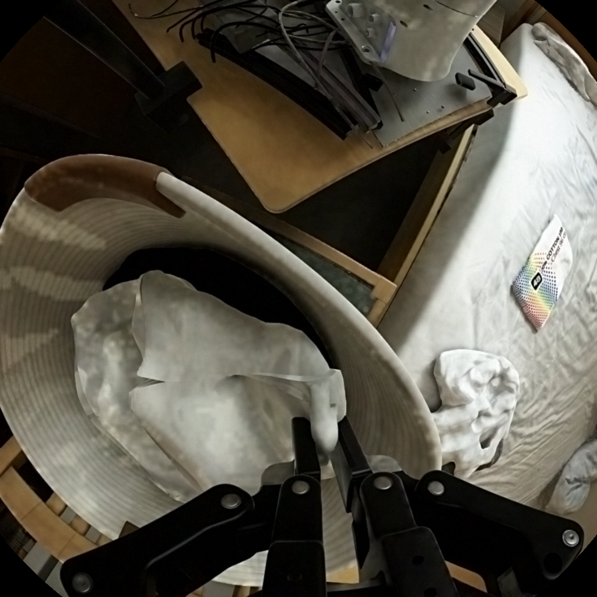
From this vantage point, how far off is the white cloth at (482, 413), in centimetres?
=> 42.3 cm
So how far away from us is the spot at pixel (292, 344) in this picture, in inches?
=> 4.6 in
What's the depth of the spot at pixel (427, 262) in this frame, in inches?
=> 21.4 in
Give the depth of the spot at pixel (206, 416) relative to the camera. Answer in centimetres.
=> 11.8 cm
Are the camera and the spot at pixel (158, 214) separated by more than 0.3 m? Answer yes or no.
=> no
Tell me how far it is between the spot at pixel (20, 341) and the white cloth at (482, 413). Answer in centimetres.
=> 76.7 cm
